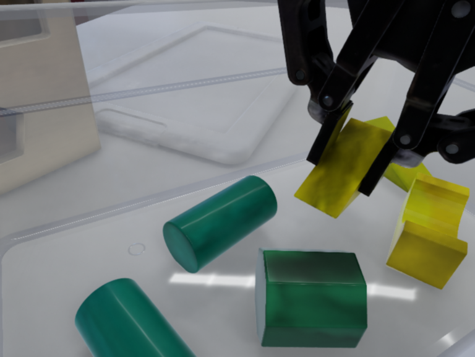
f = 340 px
[request] To pick up the yellow arch seen at (422, 251), how wide is it across? Answer in millimeters. Tell me briefly.
[reply] roughly 40 mm
[request] hey which is further back, the green block seen at (302, 308) or the green cylinder block seen at (198, 230)
Tell me briefly.
[reply] The more distant is the green cylinder block.
[request] How wide is the green block seen at (302, 308), so I know how far to open the claw? Answer in millimeters. Tell me briefly.
[reply] About 48 mm, judging by the image.
[request] Grasp planning: width of the green cylinder block seen at (198, 230)? Answer in millimeters. Tell me briefly.
[reply] 28 mm, roughly.
[request] What's the biggest dimension of the green cylinder block seen at (198, 230)? Answer in millimeters. Tell me briefly.
[reply] Best guess, 65 mm.
